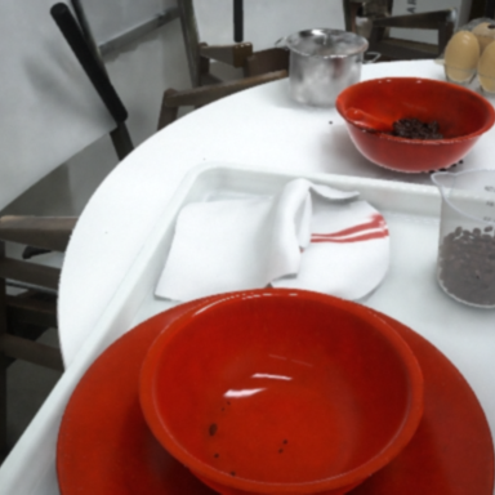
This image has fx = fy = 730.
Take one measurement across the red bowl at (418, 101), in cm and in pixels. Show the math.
Physical span ≈ 14.5 cm
Edges: (345, 125), (493, 125)
Span in the image = 493 − 345 = 148 px
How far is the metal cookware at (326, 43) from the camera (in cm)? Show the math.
Physical span ≈ 9.9 cm
Edges: (286, 43), (368, 43)
Span in the image = 368 − 286 = 82 px
Depth = focal length × physical span / span in the image = 730 × 9.9 / 82 = 88.1 cm
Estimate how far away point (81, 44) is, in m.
1.19
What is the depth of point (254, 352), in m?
0.49
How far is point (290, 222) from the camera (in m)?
0.55
